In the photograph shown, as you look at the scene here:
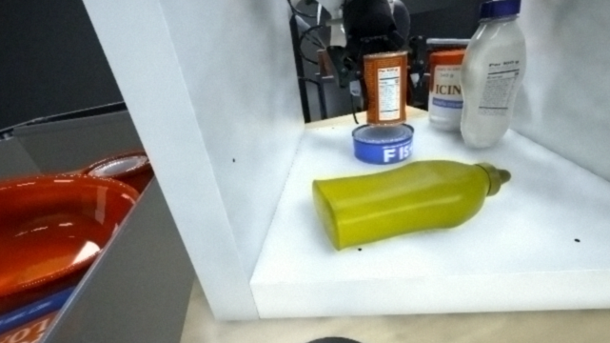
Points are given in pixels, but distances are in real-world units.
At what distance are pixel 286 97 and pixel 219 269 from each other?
27.1cm

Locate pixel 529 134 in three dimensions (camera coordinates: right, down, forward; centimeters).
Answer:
(31.2, -5.1, 36.2)

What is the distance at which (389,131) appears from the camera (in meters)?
0.377

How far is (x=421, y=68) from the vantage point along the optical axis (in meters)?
0.353

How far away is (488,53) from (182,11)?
0.320 m

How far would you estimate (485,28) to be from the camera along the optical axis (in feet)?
0.996

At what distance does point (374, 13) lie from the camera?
36.8 centimetres

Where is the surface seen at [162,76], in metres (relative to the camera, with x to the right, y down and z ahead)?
(-0.074, -0.049, 0.148)

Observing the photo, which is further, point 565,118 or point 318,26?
point 318,26

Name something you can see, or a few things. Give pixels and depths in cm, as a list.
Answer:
- blue can [400,138]: 34.0 cm
- red can [393,77]: 32.2 cm

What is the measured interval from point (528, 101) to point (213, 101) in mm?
411

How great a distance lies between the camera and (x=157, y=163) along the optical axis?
0.171m

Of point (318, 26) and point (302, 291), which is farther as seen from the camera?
point (318, 26)

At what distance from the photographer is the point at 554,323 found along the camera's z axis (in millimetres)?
182

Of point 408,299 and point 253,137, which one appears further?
point 253,137

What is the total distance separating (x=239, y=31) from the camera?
0.234 metres

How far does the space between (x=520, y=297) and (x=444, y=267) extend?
57 mm

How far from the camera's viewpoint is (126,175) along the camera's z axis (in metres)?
0.346
